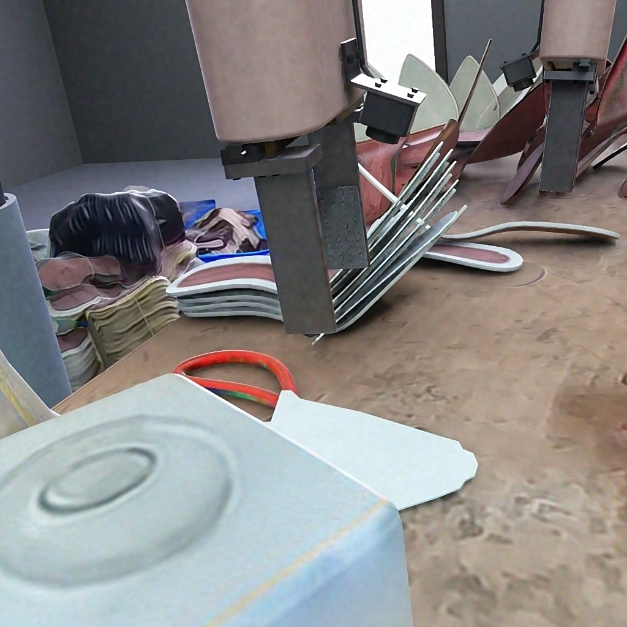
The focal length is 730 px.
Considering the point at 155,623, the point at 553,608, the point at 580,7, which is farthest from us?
the point at 580,7

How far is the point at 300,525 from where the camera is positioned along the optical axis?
0.528 feet

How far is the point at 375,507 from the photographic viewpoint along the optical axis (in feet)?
0.54

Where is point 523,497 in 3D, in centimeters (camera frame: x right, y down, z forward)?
(9.8, 8.6, 34.0)

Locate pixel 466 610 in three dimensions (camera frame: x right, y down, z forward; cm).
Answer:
(5.9, 11.5, 28.2)

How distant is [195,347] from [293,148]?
0.849 ft

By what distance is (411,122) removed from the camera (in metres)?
0.35

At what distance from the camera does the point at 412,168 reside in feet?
2.73

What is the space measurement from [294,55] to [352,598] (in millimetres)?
211

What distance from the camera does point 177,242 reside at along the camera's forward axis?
194.4 centimetres

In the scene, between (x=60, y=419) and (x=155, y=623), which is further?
(x=60, y=419)

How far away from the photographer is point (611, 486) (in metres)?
0.34

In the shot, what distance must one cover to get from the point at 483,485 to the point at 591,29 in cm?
36.6

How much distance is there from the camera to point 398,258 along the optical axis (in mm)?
548

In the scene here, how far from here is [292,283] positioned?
351 millimetres

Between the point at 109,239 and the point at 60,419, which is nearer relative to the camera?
the point at 60,419

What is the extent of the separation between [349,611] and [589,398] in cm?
29.5
